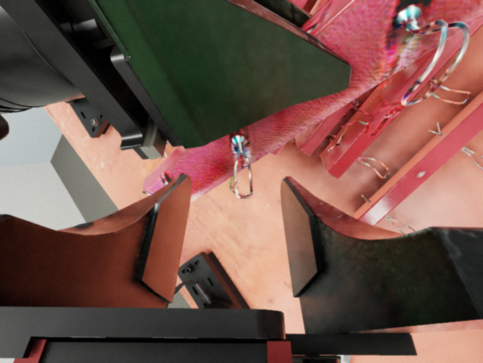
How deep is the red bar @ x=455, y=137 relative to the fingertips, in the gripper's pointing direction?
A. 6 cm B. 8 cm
A
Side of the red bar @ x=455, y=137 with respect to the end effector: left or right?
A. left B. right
B
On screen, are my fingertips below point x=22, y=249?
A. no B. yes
A
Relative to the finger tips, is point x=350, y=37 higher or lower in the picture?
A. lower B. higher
B
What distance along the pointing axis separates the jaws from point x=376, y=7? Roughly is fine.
2 cm
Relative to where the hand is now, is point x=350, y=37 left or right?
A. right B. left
A
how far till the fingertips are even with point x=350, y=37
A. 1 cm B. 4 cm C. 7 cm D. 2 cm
D
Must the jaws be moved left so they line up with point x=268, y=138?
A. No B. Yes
A
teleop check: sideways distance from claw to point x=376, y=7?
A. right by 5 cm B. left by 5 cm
A
